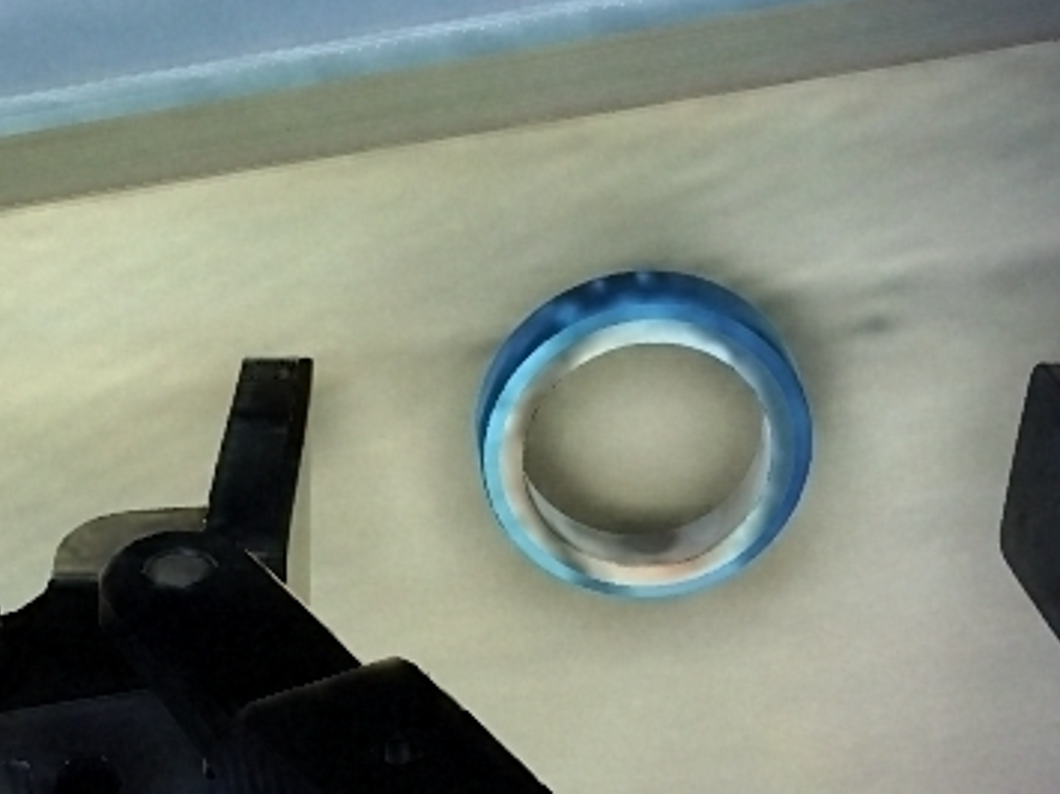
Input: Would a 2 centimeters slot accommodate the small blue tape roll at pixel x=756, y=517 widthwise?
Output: No
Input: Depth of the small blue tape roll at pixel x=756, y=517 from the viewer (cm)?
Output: Around 18.1 centimeters.
